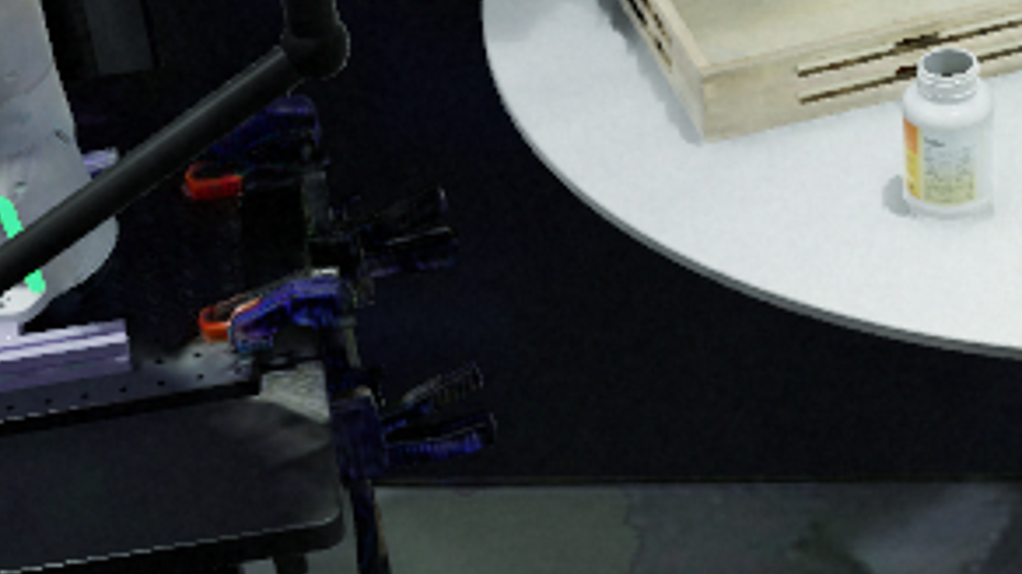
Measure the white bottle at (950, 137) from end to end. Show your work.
Physical size ≈ 10.5 cm
Edge pixels: (950, 49), (950, 220)
Size in pixels = 220 − 49 = 171 px
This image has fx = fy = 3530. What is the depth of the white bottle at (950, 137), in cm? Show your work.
Depth = focal length × physical size ÷ size in pixels = 3530 × 10.5 ÷ 171 = 216.8 cm
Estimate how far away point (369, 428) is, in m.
2.380
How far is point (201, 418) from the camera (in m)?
2.310
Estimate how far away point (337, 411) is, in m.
2.369
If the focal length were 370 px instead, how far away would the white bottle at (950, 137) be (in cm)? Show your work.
Depth = focal length × physical size ÷ size in pixels = 370 × 10.5 ÷ 171 = 22.7 cm
